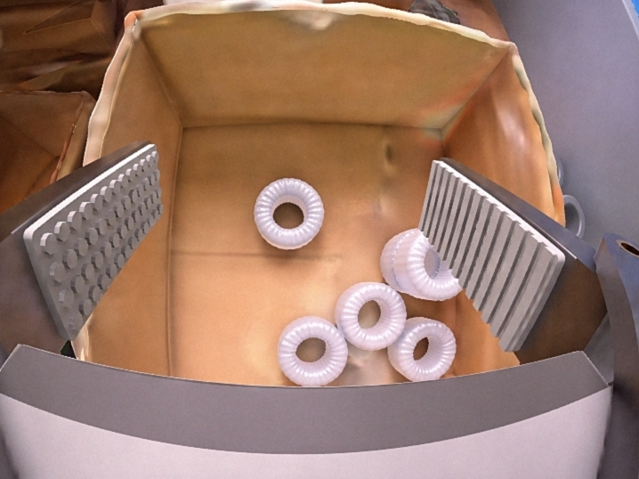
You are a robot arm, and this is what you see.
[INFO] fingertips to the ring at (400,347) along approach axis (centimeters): 10.7
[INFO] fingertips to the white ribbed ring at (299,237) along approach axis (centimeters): 16.4
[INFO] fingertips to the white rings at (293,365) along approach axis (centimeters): 9.7
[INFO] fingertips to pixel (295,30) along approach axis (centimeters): 15.7
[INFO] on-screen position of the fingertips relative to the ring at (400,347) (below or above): above
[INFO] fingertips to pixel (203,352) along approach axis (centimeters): 13.0
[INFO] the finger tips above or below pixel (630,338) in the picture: above
